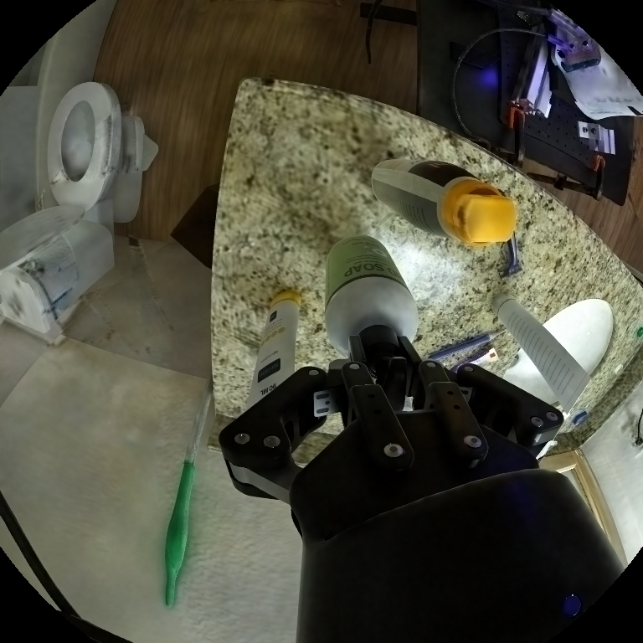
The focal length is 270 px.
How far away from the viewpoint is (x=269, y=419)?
87mm

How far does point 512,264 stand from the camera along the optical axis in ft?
0.958

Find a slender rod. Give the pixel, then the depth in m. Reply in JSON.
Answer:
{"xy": [178, 532], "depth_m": 0.268}

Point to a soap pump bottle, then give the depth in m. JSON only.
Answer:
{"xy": [373, 284], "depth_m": 0.166}

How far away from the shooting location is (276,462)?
0.074 m

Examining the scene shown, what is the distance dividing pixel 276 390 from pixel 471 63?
500 mm

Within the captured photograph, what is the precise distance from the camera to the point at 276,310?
1.009ft

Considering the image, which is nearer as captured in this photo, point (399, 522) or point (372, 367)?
point (399, 522)

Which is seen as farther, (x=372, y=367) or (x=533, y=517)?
(x=372, y=367)

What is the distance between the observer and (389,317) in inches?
6.33

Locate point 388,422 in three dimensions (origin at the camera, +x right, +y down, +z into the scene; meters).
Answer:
(0.021, 0.032, 0.079)

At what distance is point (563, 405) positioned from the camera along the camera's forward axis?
211mm

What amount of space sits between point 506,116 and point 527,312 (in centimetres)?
31.4

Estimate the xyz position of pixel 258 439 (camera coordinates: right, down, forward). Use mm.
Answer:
(-20, 37, 78)

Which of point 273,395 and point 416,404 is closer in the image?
point 273,395

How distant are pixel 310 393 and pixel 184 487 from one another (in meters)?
0.374

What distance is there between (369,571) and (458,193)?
138 mm

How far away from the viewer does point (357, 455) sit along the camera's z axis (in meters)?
0.074

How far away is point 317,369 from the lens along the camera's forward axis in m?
0.119
